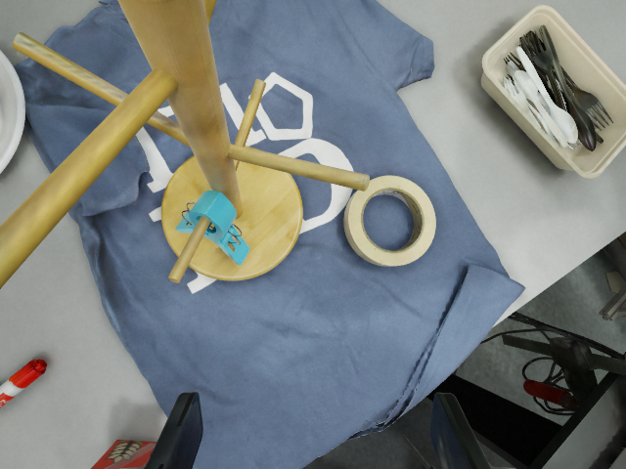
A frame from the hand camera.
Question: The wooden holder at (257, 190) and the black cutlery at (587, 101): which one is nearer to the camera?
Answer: the wooden holder

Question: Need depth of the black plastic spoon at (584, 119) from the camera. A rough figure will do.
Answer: about 19 in

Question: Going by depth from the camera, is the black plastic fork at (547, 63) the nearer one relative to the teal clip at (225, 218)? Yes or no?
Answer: no

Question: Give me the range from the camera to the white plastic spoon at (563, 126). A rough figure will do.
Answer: about 19 in

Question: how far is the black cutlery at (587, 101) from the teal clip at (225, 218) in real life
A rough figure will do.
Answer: about 22 in

